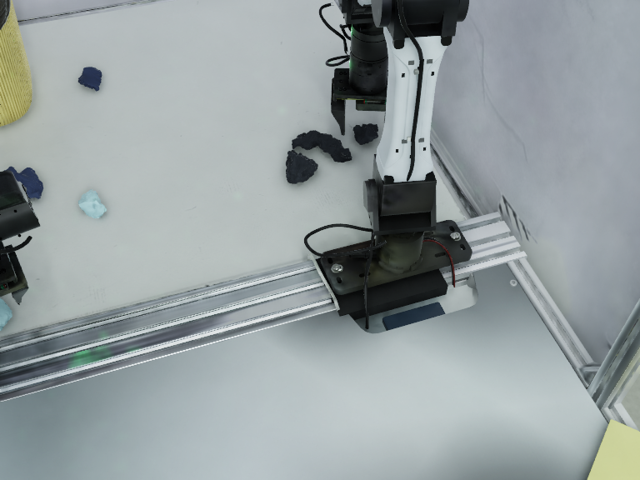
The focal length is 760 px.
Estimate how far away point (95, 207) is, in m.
1.12
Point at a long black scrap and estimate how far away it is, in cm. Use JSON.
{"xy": [309, 142], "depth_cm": 120.3}
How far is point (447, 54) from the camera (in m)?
1.17
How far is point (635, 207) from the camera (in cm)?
83.2
